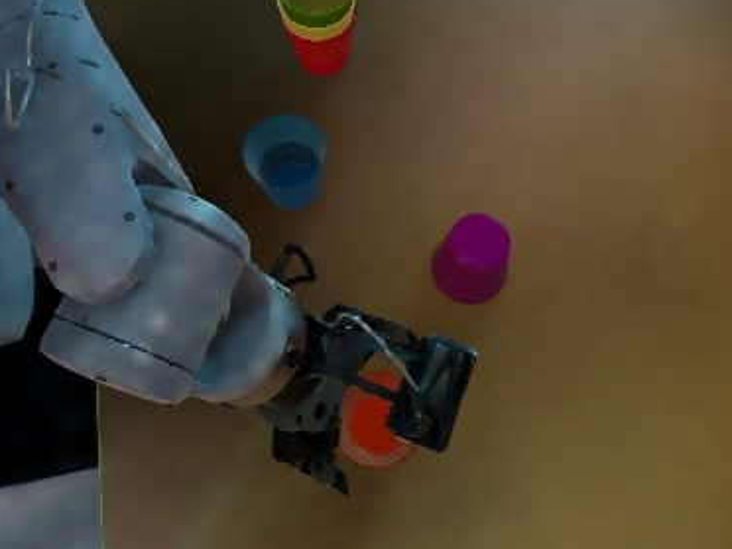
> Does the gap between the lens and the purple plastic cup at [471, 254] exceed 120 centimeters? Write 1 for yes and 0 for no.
0
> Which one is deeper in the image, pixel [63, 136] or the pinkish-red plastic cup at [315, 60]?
The pinkish-red plastic cup at [315, 60] is farther.
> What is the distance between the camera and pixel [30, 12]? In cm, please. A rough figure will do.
Depth: 44 centimeters.
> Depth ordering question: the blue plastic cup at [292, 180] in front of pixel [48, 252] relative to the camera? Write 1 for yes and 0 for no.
0
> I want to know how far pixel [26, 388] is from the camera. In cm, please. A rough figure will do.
Estimated at 113 centimeters.
